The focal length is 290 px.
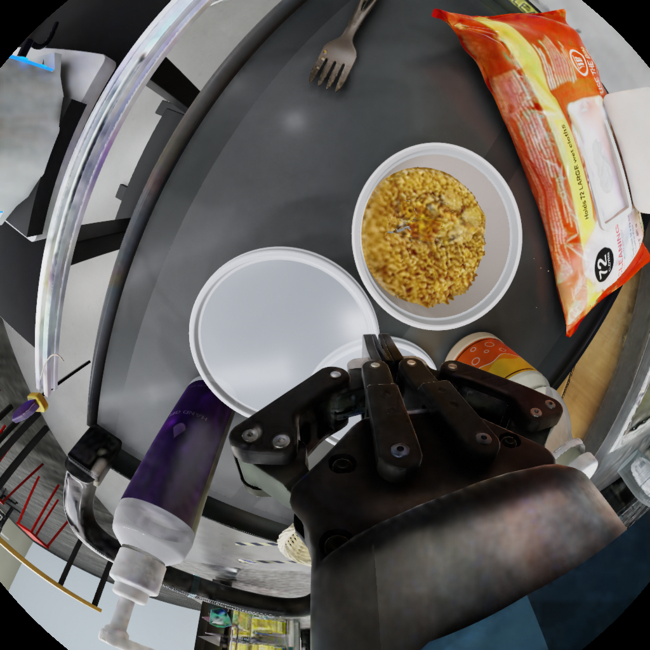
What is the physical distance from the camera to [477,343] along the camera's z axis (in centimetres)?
20.2

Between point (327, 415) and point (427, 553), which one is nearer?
point (427, 553)

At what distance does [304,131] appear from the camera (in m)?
0.163

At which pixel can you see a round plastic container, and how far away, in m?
[499, 278], 0.171 m

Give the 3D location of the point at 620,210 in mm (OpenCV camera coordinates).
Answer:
(263, -102, 140)

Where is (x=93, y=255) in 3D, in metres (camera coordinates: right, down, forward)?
(-0.483, -0.145, 0.446)

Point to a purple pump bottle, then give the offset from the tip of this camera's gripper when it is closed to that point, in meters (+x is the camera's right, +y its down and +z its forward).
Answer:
(160, 515), offset (-0.111, 0.080, -0.068)

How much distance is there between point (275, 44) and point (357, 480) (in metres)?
0.258

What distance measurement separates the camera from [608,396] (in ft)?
0.918

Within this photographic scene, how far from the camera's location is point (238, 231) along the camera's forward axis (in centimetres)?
18.7

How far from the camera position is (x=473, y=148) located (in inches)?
6.58

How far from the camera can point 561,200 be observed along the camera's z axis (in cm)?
15.1

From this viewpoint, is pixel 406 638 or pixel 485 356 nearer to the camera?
pixel 406 638

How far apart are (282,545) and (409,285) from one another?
11.66 inches

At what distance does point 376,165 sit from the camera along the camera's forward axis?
17.4 cm

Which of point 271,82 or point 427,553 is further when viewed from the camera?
point 271,82

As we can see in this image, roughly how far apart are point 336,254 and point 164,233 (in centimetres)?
13.0

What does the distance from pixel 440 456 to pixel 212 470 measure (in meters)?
0.147

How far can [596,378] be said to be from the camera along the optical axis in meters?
0.325
